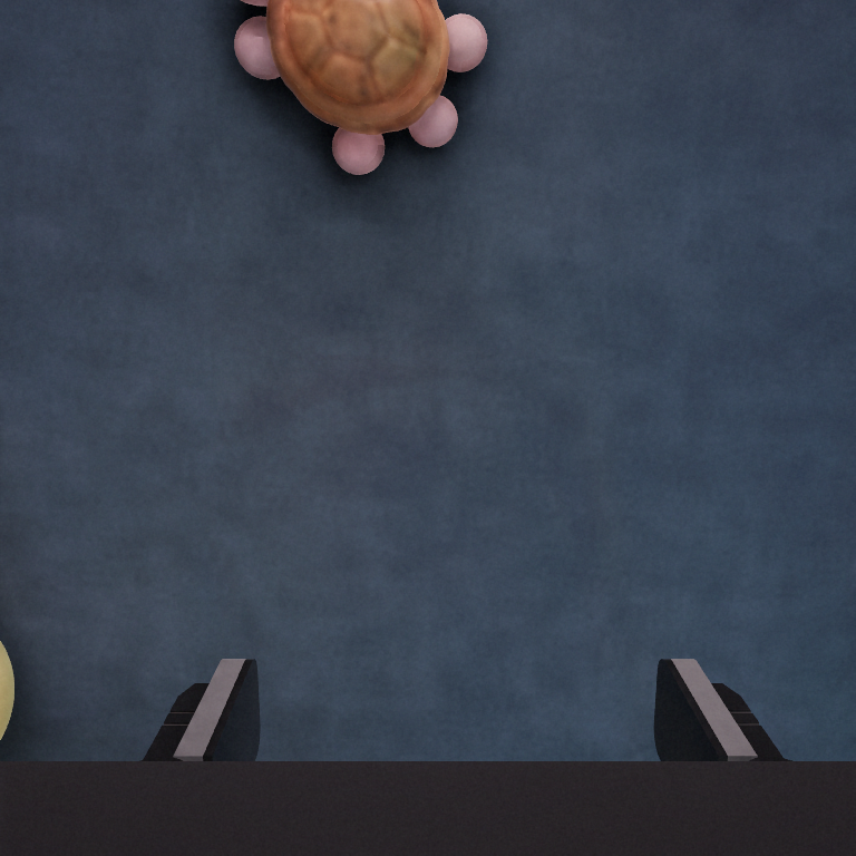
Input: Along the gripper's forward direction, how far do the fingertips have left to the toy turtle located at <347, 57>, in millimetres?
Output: 75 millimetres from the fingertips.
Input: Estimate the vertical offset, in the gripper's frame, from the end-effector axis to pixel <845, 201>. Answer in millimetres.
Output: It's 108 millimetres up in the gripper's frame.
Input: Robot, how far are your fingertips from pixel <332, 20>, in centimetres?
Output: The fingertips are 17.4 centimetres from pixel <332, 20>.
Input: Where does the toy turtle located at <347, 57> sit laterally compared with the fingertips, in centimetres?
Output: About 2.8 centimetres left.
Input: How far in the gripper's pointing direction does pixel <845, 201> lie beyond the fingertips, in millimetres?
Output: 105 millimetres ahead.
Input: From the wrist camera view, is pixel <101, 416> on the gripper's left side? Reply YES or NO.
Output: YES
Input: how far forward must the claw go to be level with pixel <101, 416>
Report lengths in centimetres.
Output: About 10.1 centimetres.
